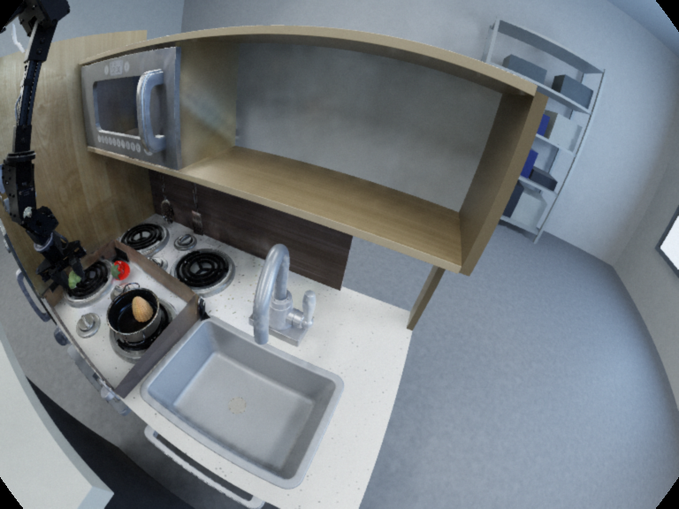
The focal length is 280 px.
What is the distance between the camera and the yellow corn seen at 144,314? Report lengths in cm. 36.2 centimeters
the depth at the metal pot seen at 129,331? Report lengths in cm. 34.5 centimeters
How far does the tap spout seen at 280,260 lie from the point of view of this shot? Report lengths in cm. 30.4 centimeters
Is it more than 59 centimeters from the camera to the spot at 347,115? No
